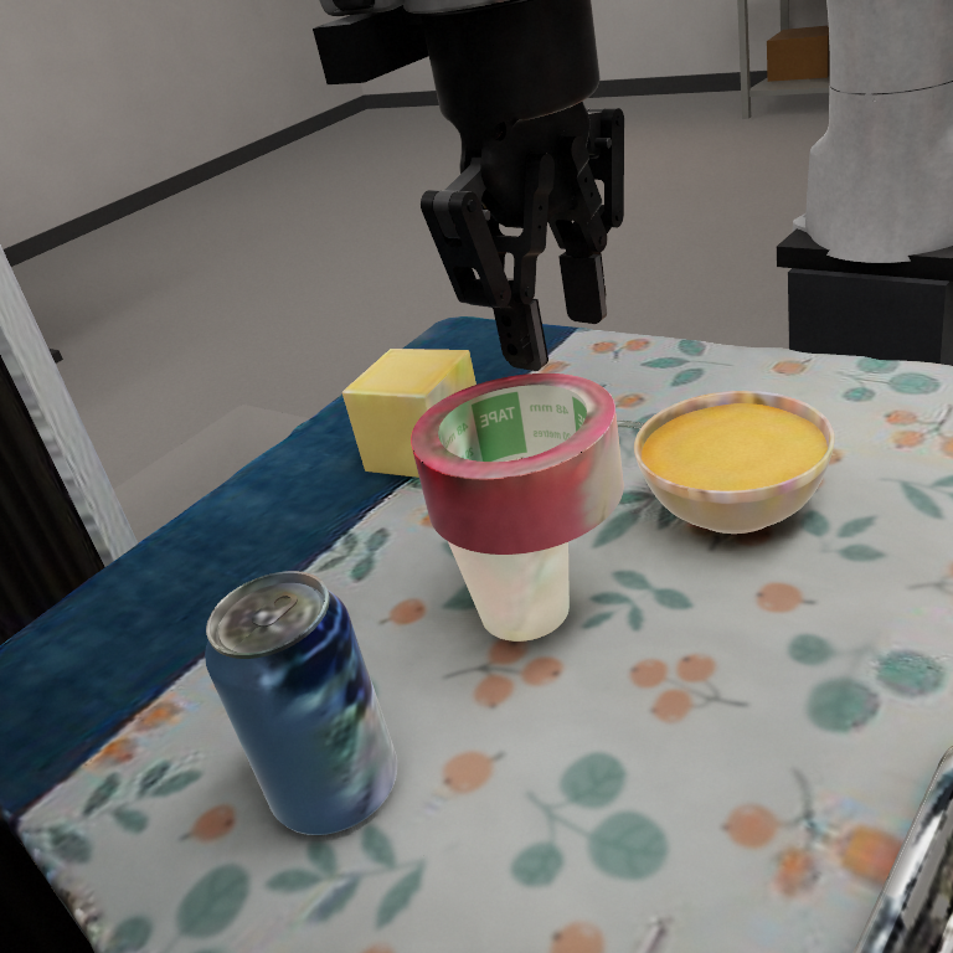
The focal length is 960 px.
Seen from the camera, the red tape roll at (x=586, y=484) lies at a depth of 46.8 cm.
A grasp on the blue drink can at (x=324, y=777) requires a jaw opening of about 6.4 cm.
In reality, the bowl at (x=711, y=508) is 10.8 cm wide.
